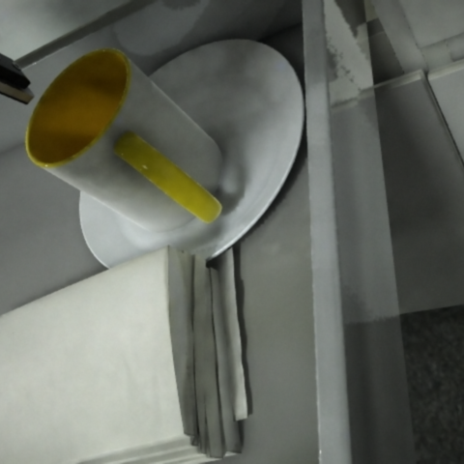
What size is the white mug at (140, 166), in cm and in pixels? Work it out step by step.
Physical span: about 12.3 cm
Opposite edges: (51, 82), (194, 218)
Apparent span = sqrt((194 - 51)^2 + (218 - 82)^2) = 197 px
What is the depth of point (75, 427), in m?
0.283
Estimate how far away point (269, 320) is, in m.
0.308
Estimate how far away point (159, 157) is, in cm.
28.6
